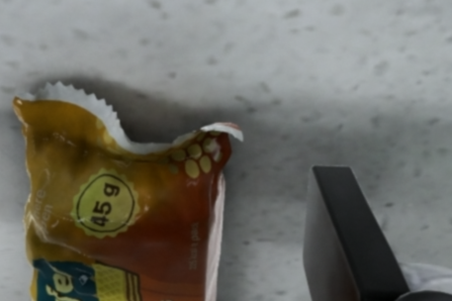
Query: left/right distance from the fingertips to the spot at pixel x=93, y=16
Result: 0.5 centimeters to the left, approximately.
Query: Project the fingertip-to-spot at pixel x=93, y=16 vector onto the approach axis: how long is it?
Result: Roughly 1.4 centimeters.
Query: how far do the fingers have to go forward to get to the spot at pixel x=133, y=169
Result: The spot at pixel x=133, y=169: 0.6 centimeters.
Query: lateral delta fingertips to the spot at pixel x=133, y=169
Result: Close to 0.3 centimeters to the right.
Query: Need the vertical delta between the gripper's pointing axis and the spot at pixel x=93, y=16 in tool coordinates.
Result: Roughly 3.1 centimeters up.
